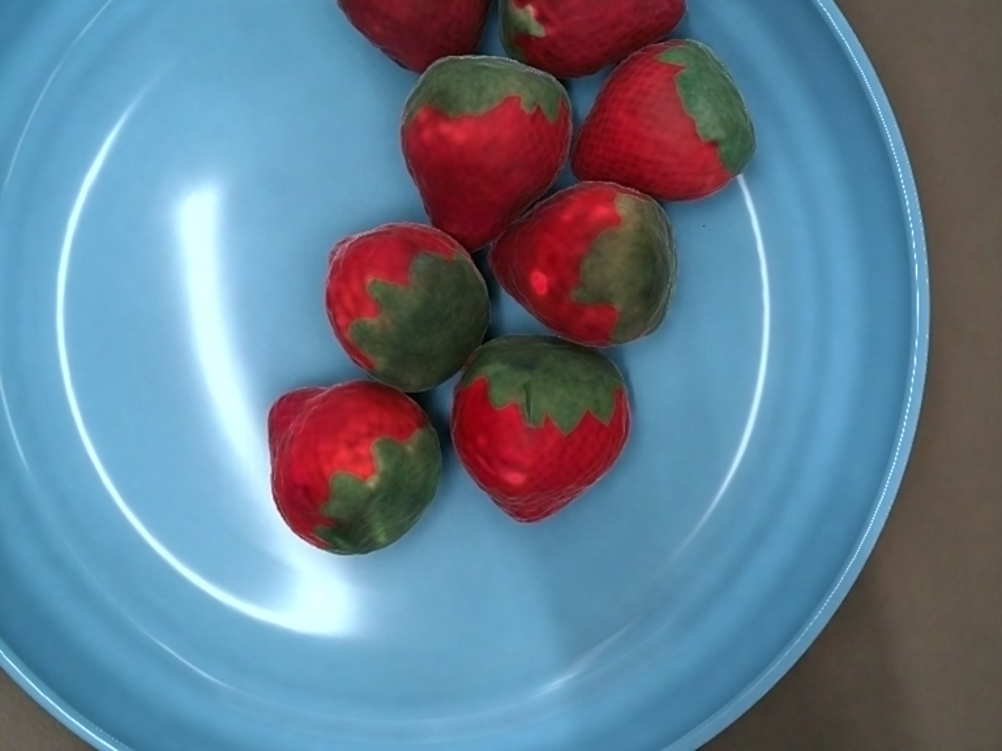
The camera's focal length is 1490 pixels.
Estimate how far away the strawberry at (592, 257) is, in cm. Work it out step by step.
Actual size: about 3.3 cm
Edge pixels: (537, 203), (660, 325)
Apparent size = sqrt((660 - 537)^2 + (325 - 203)^2) = 173 px
Distance = focal length * actual size / apparent size = 1490 * 3.3 / 173 = 28.4 cm
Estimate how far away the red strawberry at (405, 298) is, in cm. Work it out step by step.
Actual size: about 3.2 cm
Edge pixels: (382, 225), (434, 387)
Apparent size = sqrt((434 - 382)^2 + (387 - 225)^2) = 170 px
Distance = focal length * actual size / apparent size = 1490 * 3.2 / 170 = 28.0 cm
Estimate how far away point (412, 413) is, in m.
0.28
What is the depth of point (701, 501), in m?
0.31
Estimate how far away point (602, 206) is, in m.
0.27
